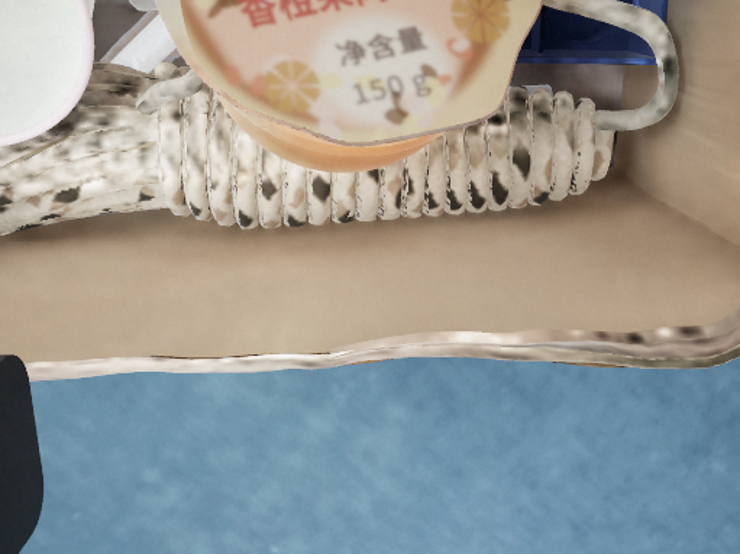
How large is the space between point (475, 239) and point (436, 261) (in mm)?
21

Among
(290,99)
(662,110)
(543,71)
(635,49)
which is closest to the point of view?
(290,99)

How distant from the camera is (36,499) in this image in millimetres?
111

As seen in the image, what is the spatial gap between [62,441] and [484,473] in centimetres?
16.5

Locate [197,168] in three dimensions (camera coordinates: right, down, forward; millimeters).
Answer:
(-47, -29, 255)

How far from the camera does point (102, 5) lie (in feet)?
1.03

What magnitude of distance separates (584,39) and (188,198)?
5.54 inches

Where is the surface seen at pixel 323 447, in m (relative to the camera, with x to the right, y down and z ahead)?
(-0.018, 0.067, 0.366)

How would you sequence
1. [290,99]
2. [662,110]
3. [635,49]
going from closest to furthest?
[290,99], [662,110], [635,49]

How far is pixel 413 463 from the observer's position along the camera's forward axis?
36.6 centimetres

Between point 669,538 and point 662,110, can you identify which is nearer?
point 662,110

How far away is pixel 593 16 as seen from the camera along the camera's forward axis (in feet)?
0.79

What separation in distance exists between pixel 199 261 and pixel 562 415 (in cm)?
17.4

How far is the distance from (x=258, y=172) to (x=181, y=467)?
16.0cm

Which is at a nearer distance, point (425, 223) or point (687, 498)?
point (425, 223)

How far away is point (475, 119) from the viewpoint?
20.4 centimetres

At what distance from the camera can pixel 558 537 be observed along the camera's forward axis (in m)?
0.37

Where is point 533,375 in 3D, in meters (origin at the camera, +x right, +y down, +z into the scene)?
(0.063, 0.038, 0.353)

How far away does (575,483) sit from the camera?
366mm

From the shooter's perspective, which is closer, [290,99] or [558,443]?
[290,99]

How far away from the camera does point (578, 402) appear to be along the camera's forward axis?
0.36 m

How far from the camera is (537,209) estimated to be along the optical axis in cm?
27.9

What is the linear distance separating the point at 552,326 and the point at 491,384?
168mm
